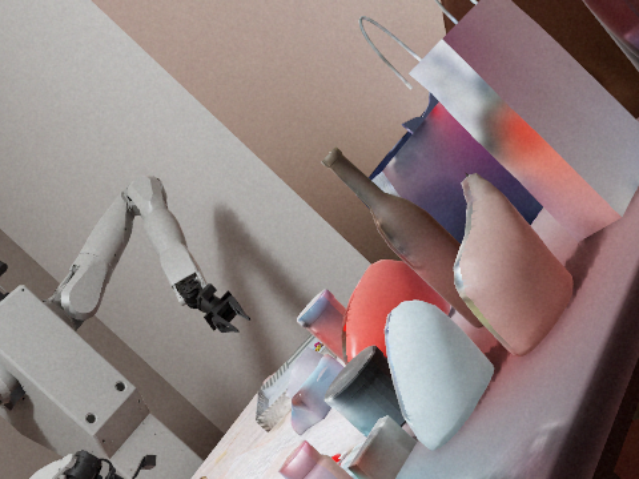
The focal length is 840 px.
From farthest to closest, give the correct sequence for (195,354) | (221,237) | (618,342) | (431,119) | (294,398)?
(195,354), (221,237), (294,398), (431,119), (618,342)

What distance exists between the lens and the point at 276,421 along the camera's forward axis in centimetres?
184.6

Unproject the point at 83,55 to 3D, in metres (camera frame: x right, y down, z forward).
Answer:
(-0.830, -0.647, 2.927)

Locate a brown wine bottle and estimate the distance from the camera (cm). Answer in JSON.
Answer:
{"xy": [410, 229], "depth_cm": 115.9}

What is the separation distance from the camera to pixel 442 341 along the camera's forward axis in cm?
98.1

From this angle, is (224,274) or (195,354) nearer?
(224,274)

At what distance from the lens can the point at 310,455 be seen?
3.135ft

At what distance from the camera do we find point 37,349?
219.5 centimetres

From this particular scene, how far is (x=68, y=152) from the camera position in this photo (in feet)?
10.96

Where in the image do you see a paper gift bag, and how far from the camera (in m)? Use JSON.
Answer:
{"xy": [590, 186], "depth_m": 1.062}

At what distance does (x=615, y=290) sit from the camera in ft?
2.98

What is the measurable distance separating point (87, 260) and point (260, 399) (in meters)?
0.74

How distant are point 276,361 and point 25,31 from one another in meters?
1.61

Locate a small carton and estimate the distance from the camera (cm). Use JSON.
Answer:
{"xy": [381, 462], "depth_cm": 101.1}

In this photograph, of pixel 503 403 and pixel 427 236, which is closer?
pixel 503 403

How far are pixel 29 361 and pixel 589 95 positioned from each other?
5.259 ft

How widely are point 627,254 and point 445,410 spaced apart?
0.895 ft

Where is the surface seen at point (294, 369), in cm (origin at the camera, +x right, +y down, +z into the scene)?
(-4.6, 24.3, 157.0)

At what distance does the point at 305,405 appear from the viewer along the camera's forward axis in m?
1.52

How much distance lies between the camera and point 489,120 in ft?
3.52
